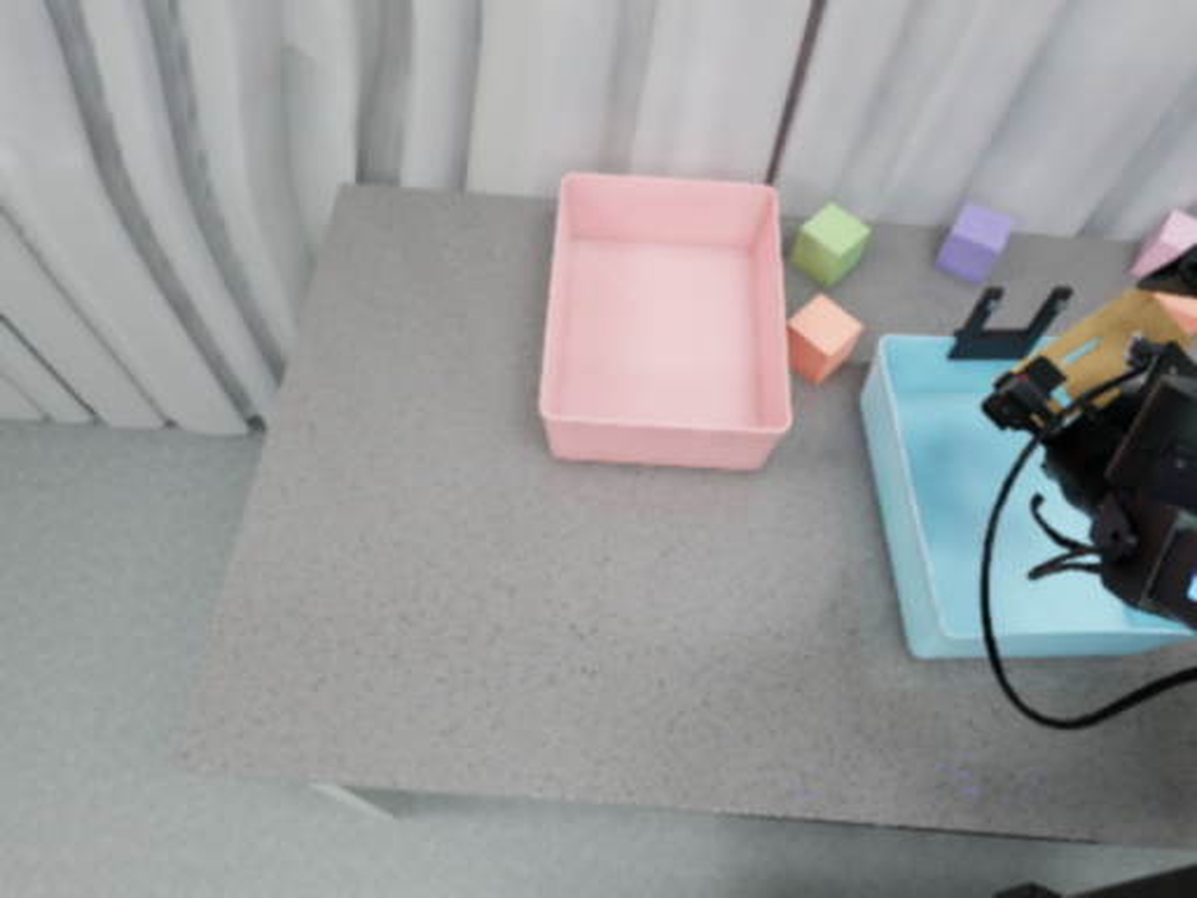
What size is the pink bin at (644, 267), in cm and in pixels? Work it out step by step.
Physical span ≈ 25.5 cm
Opposite edges: (547, 315), (785, 329)
Apparent span = √((785 − 547)² + (329 − 315)²) = 238 px
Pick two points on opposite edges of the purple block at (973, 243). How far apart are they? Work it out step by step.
Physical span ≈ 6.3 cm
Opposite edges: (949, 231), (998, 256)
Apparent span = √((998 − 949)² + (256 − 231)²) = 55 px
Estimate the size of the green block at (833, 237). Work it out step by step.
Physical span ≈ 8.5 cm
Opposite edges: (806, 275), (849, 215)
Apparent span = √((849 − 806)² + (275 − 215)²) = 74 px
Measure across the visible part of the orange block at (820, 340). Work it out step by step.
Physical span ≈ 8.0 cm
Opposite edges: (795, 314), (842, 362)
Apparent span = √((842 − 795)² + (362 − 314)²) = 67 px
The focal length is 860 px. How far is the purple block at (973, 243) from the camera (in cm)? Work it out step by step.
Depth = focal length × physical span / apparent span = 860 × 6.3 / 55 = 98.5 cm
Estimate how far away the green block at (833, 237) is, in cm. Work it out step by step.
Depth = focal length × physical span / apparent span = 860 × 8.5 / 74 = 98.8 cm
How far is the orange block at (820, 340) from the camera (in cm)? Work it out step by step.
Depth = focal length × physical span / apparent span = 860 × 8.0 / 67 = 102.7 cm
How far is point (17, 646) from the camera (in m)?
1.568
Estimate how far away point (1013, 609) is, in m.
0.861
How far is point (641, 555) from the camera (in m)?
0.880
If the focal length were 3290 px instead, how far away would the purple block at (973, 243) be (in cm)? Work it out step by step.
Depth = focal length × physical span / apparent span = 3290 × 6.3 / 55 = 376.9 cm
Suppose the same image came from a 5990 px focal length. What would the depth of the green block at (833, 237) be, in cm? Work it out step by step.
Depth = focal length × physical span / apparent span = 5990 × 8.5 / 74 = 688.0 cm
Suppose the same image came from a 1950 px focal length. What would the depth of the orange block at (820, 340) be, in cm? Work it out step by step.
Depth = focal length × physical span / apparent span = 1950 × 8.0 / 67 = 232.8 cm
